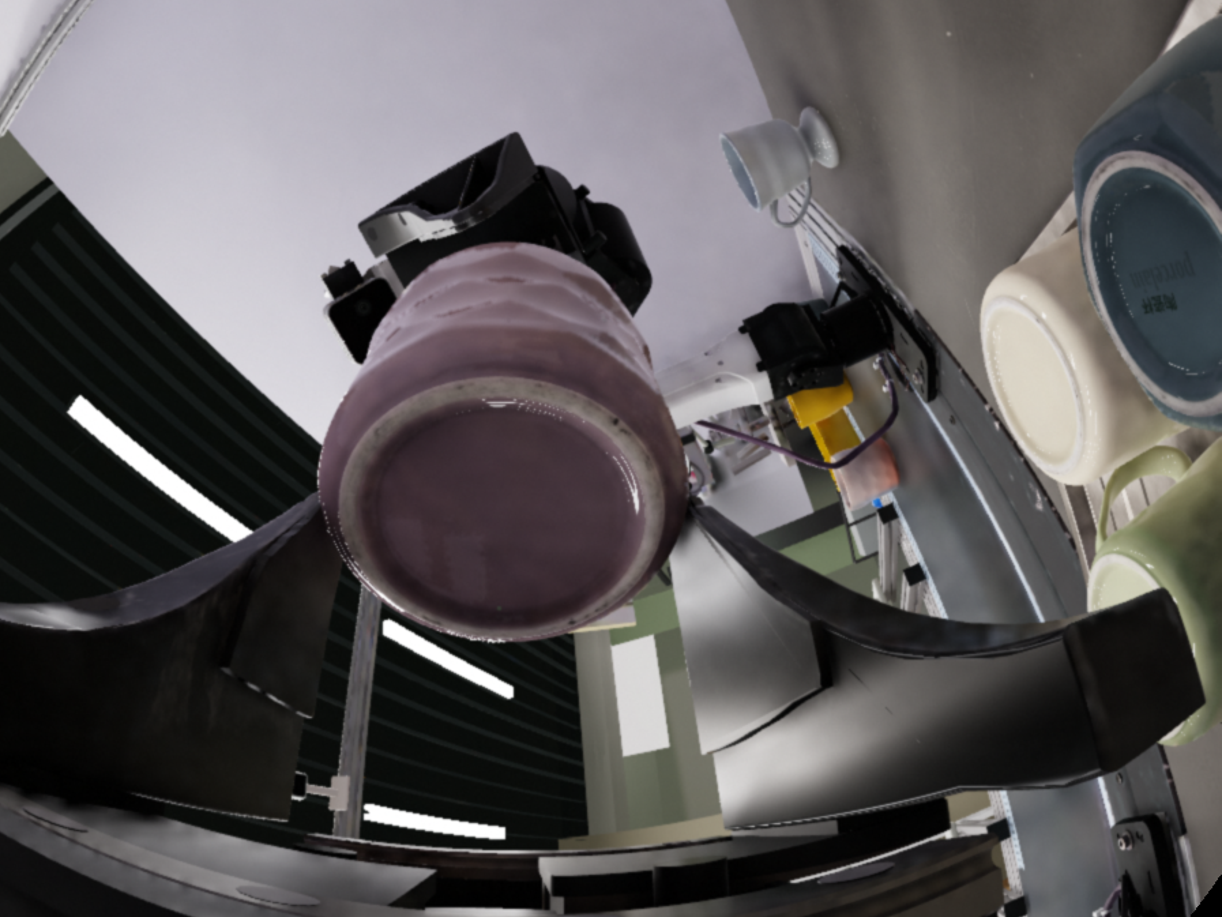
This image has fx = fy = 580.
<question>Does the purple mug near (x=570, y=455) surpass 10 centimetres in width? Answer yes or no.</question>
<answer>No</answer>
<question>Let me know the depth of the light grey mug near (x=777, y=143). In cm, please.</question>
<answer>46.9 centimetres, roughly.</answer>
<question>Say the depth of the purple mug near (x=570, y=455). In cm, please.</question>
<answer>The camera is 11.6 centimetres from the purple mug near (x=570, y=455).</answer>
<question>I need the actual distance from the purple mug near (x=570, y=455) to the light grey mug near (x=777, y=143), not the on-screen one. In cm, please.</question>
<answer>Looks like 48.1 centimetres.</answer>
